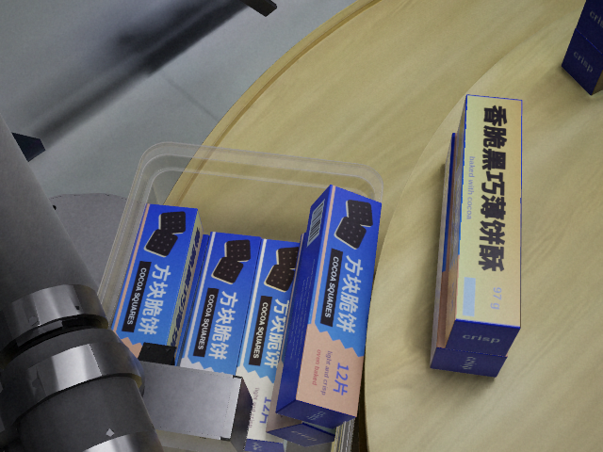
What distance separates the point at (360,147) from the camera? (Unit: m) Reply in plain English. Measured from the camera, the point at (360,147) is 0.955 metres away.
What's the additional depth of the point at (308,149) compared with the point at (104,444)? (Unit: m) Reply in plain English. The distance from the camera to the point at (308,149) exceeds that to the point at (104,444) by 0.600 metres.
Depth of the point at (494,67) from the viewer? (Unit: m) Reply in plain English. The point at (494,67) appears at a camera distance of 0.818 metres.
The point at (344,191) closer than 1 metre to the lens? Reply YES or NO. YES
